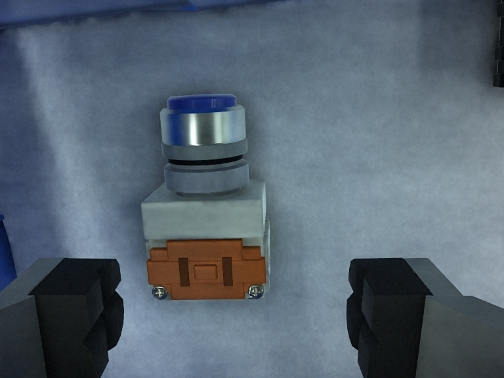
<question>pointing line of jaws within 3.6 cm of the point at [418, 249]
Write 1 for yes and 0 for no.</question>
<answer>0</answer>
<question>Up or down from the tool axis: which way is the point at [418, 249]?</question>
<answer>Move the gripper down.</answer>
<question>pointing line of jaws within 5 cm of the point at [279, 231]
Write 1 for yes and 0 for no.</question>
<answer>1</answer>
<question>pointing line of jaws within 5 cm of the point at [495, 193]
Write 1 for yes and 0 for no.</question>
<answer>0</answer>
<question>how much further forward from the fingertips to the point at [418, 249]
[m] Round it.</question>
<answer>Approximately 0.07 m.</answer>
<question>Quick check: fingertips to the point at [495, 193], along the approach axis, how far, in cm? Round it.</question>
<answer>7 cm along the approach axis.</answer>
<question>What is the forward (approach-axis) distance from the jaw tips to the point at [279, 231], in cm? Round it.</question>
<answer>7 cm from the fingertips.</answer>
